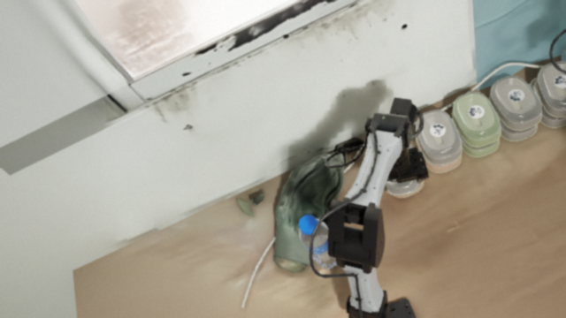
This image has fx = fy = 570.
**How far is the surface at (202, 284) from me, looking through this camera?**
1.52m

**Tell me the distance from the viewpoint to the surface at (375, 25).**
1.34m

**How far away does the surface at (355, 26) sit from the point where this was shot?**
1.32m

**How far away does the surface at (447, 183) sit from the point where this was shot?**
1.47m

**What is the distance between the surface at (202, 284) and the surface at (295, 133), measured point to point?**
0.47m

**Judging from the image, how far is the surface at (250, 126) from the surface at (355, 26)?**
0.36m

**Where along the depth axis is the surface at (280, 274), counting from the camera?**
1.47m

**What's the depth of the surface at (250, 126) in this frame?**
1.45m

